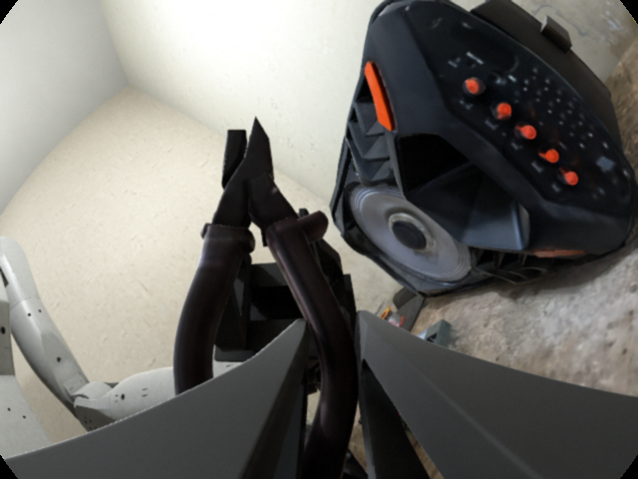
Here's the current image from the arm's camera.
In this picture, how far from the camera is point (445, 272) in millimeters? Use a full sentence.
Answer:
The camera is separated from point (445, 272) by 351 mm.
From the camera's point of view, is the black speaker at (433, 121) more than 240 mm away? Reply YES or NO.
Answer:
NO
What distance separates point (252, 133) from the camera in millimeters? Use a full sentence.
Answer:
In camera coordinates, point (252, 133) has a depth of 95 mm.
